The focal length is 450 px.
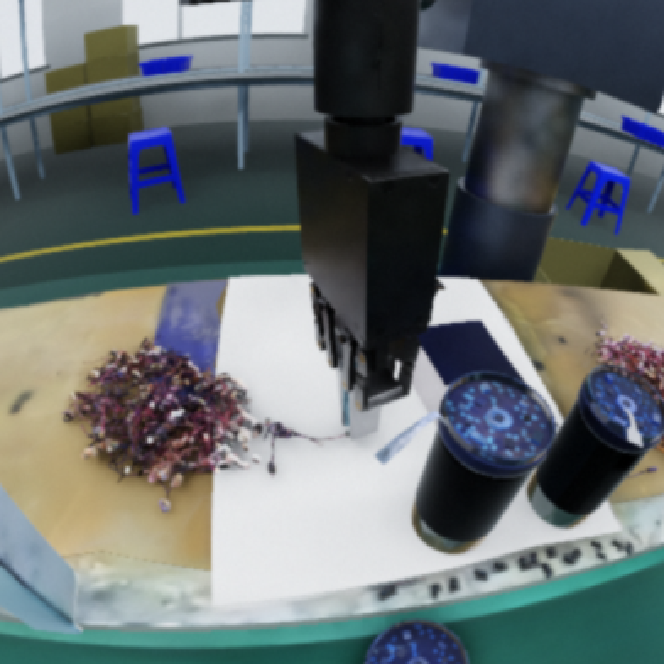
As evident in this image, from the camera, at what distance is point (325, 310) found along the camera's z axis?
11.12 inches

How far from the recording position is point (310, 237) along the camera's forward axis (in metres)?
0.26

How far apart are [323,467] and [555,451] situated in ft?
0.57

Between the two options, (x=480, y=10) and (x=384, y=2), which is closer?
(x=384, y=2)

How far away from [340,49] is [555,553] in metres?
0.34

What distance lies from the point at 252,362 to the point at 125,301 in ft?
0.67

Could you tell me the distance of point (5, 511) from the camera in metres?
0.18

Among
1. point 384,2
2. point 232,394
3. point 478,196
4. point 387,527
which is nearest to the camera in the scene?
point 384,2

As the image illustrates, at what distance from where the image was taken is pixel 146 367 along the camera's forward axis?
39.4cm

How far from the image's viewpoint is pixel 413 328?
0.24m

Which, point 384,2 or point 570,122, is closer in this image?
point 384,2

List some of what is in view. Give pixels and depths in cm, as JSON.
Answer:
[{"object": "black cylinder", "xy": [468, 514], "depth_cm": 23.3}]

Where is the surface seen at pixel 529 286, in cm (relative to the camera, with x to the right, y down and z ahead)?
(27.0, -6.9, 57.3)

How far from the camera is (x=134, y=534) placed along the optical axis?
27.6 cm

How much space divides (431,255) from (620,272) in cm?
170.2

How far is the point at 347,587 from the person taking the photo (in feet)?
0.83

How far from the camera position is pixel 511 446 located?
208 mm

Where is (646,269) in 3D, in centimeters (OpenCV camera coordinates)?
(119.0, -28.8, 141.1)
